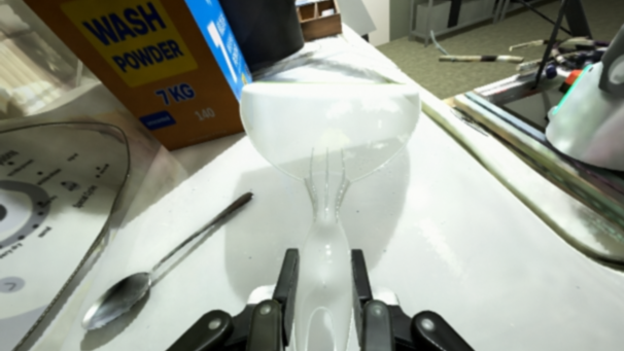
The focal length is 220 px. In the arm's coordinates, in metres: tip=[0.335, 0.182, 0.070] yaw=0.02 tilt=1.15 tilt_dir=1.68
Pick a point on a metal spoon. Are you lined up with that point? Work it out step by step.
Metal spoon: pixel (127, 300)
Where the gripper would land, going straight down: (340, 291)
Offset right in the image ≈ -0.210 m
Offset up in the image ≈ 0.004 m
Image right, in the arm's axes = (cos(yaw), sin(yaw)) = (cos(0.02), sin(0.02)) = (1.000, 0.020)
Image up, in the arm's axes = (-sin(yaw), cos(yaw)) = (-0.020, 1.000)
Move = offset right × image right + offset up × image up = -0.210 × (1.000, 0.020) + 0.004 × (-0.020, 1.000) = (-0.210, 0.000) m
Goal = tip + move = (0.335, 0.182) + (-0.210, 0.000) = (0.125, 0.182) m
Distance to move = √((-0.210)² + 0.000²) = 0.210 m
Lined up (within 0.02 m)? 0.210 ≥ 0.02, so no
